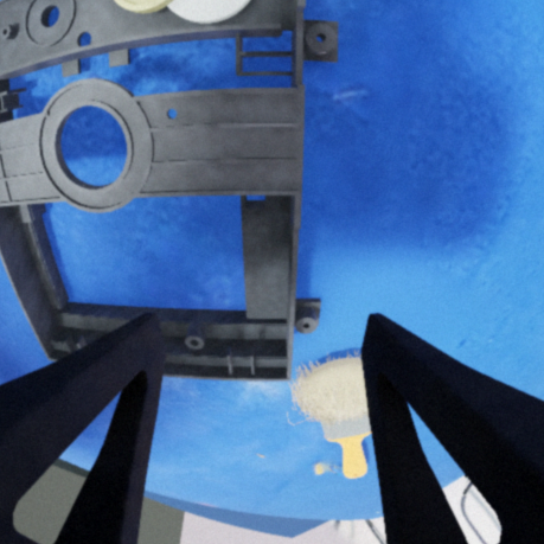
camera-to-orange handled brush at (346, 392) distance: 16.4 centimeters
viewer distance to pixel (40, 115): 7.6 centimeters
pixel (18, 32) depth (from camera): 7.4 centimeters
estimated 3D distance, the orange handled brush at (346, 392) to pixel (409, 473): 10.9 centimeters
